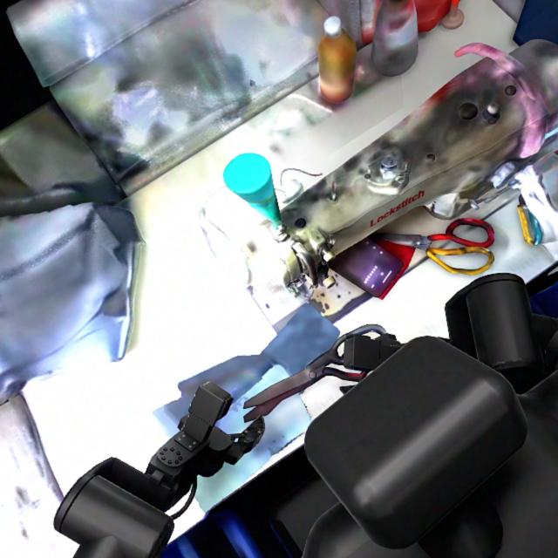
**Question:** Distance from camera: which is greater, the dark-handled scissors seen at [294, 381] or the turquoise thread cone seen at [259, 189]?
**Answer:** The dark-handled scissors is the farther one.

**Question:** camera to pixel [275, 45] distance pls
I need it in cm.
**Answer:** About 133.5 cm.

**Question:** Give the depth of the pink curved strip seen at [526, 77] relative to the camera. I need it in cm.
**Answer:** Estimated at 93.7 cm.

**Question:** In the actual world, pixel [275, 45] is how far from the pink curved strip seen at [526, 77] in cm?
**Answer:** Straight line: 60.3 cm.

**Question:** Let me know the depth of pixel [137, 61]. I need it in cm.
**Answer:** Estimated at 134.8 cm.

**Question:** how far is the dark-handled scissors seen at [294, 381] from the turquoise thread cone seen at [259, 189] in real life
I need it in cm.
**Answer:** Around 41.3 cm, point to point.

